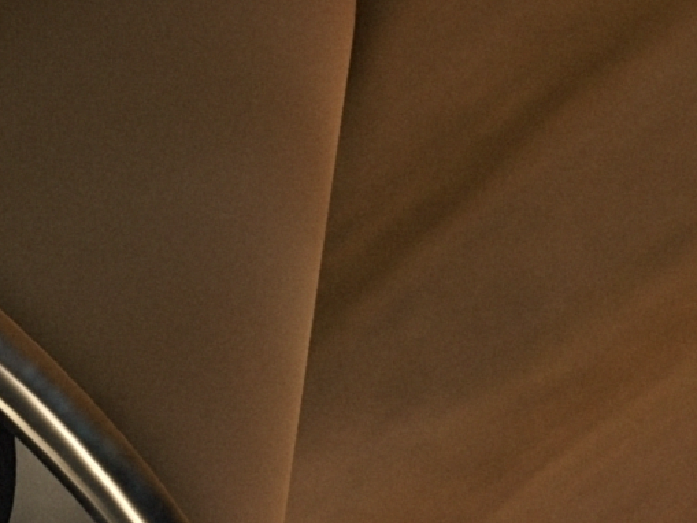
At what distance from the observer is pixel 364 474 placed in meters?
0.156

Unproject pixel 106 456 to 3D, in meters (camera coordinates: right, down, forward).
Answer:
(-0.008, 0.006, 0.056)

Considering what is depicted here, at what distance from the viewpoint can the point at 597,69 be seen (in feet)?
0.406

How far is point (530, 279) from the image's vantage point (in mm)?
138

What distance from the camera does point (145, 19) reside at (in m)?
0.073

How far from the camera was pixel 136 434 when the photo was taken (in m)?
0.063

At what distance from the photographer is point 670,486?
0.506 feet

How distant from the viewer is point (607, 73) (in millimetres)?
124

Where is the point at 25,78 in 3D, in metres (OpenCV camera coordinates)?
(-0.012, -0.007, 0.064)

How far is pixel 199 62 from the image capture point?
7.7 centimetres

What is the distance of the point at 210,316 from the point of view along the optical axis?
7.2 centimetres

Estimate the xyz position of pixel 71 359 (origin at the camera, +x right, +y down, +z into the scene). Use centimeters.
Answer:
(-1.0, 0.3, 6.0)
